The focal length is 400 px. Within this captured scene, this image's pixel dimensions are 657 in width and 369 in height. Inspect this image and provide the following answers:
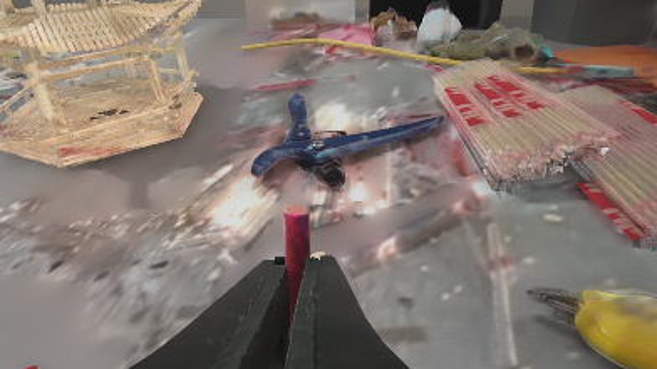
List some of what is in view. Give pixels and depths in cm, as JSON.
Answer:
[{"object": "beige stick pavilion model", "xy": [54, 138], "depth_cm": 33.4}]

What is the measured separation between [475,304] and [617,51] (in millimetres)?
578

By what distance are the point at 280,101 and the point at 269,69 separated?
0.13 metres

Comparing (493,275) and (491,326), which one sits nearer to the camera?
(491,326)

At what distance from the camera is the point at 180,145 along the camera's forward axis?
0.38 m

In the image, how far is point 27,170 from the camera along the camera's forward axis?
0.35 metres

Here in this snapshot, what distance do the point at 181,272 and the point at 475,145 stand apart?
0.25 m

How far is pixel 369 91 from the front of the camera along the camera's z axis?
48.9cm

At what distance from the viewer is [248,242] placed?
0.853 ft

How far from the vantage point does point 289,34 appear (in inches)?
30.51

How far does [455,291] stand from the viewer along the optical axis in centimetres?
22.0

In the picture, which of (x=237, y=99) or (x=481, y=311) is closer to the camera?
(x=481, y=311)

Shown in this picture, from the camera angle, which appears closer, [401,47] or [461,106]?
[461,106]

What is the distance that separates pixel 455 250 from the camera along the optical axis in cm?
24.6

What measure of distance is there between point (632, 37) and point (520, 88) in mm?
400

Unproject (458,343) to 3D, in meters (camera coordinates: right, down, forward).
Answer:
(0.062, 0.076, 0.193)

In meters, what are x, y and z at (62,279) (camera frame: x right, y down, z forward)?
(-0.155, 0.055, 0.239)

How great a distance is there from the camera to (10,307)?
8.74 inches
